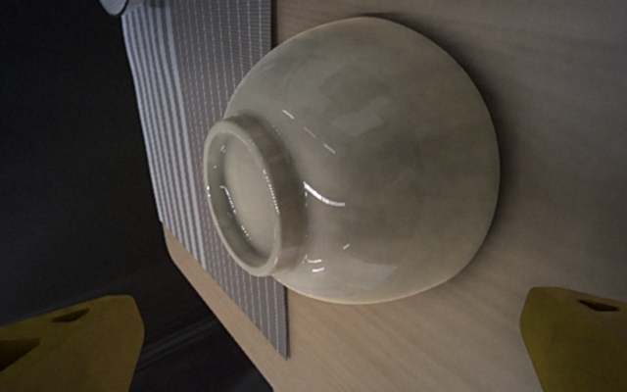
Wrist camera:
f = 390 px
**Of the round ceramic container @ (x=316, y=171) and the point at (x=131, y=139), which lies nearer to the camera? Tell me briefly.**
Should be the round ceramic container @ (x=316, y=171).

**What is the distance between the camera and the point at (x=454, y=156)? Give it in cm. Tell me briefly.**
Maybe 11.5 cm.

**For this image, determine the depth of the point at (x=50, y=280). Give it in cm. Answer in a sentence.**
The camera is 116.4 cm from the point at (x=50, y=280).

